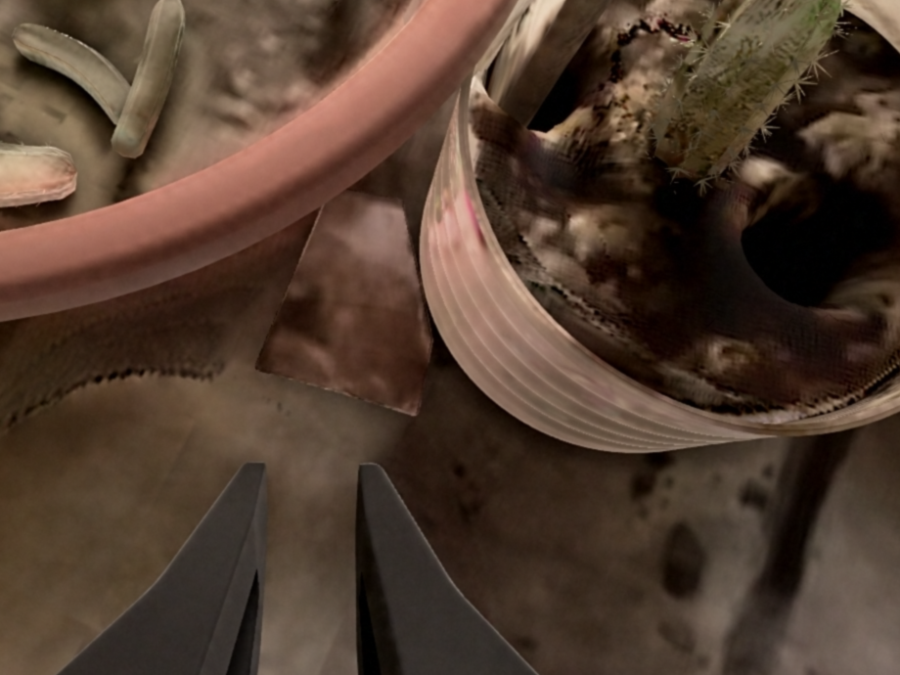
**TCP to the small pot near (624, 160), side/vertical/depth components? [metres] Format: JSON Use signs: + is right and down and forward.**
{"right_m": 0.051, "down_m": -0.039, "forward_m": 0.036}

**Please report the distance between the fingertips and the pink shard near (326, 324). [metres] Format: JSON**
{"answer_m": 0.056}

**offset fingertips→point (257, 111), gripper frame, all three axes
[metres] Format: JSON Positive means right and down and forward.**
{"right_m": -0.010, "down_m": -0.044, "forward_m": 0.047}

**To center point (769, 95) on the gripper's axis, what sideways and vertical motion is required? [metres] Format: JSON Positive means right and down.**
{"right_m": 0.062, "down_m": -0.054}

